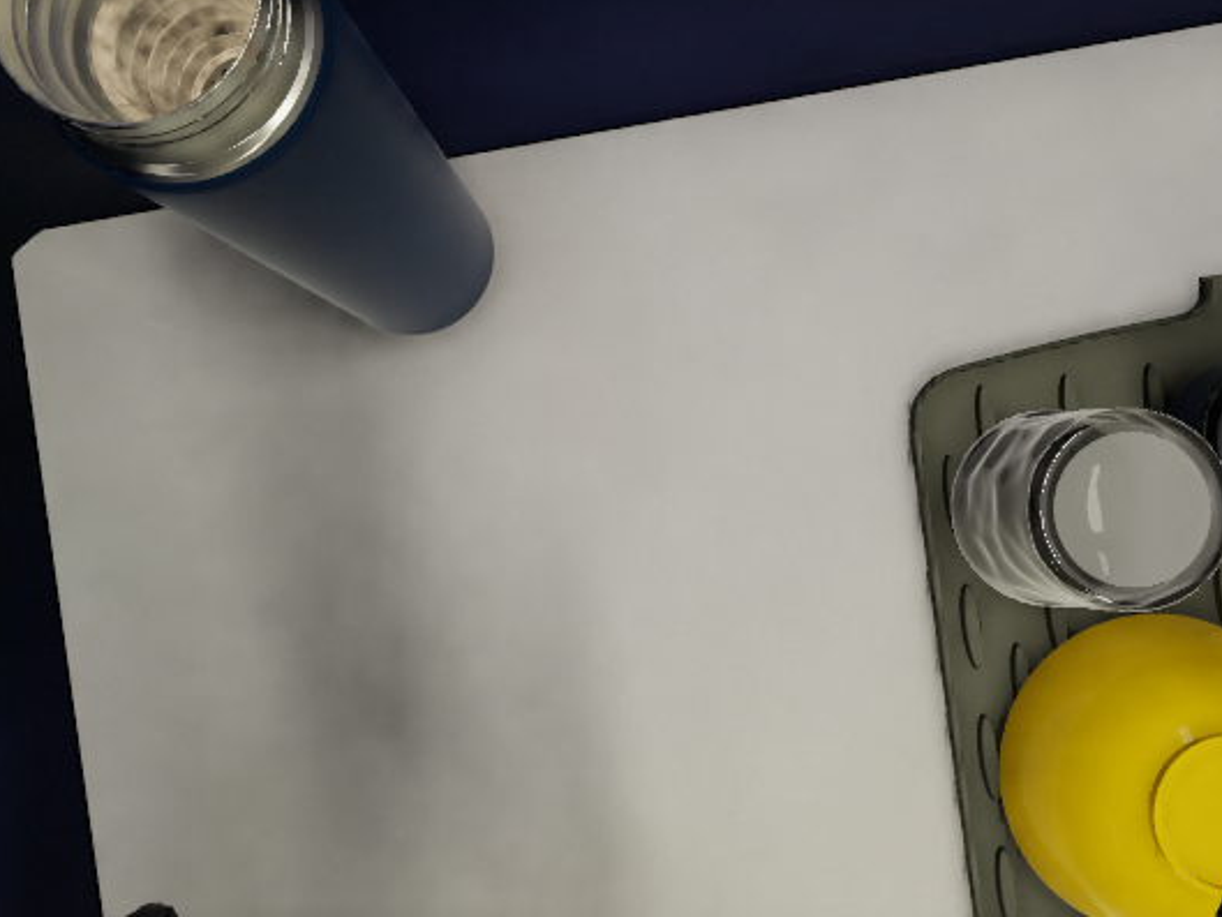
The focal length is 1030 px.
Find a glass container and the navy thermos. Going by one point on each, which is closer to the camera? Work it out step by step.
Glass container: pixel (1098, 470), depth ≈ 31.7 cm
Navy thermos: pixel (373, 209), depth ≈ 27.0 cm
Comparison: 27.0 < 31.7
Answer: navy thermos
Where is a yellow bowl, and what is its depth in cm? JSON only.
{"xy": [1158, 774], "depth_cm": 33.4}
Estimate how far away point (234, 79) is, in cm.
19.6
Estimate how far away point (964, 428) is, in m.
0.396
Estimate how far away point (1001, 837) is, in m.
0.389
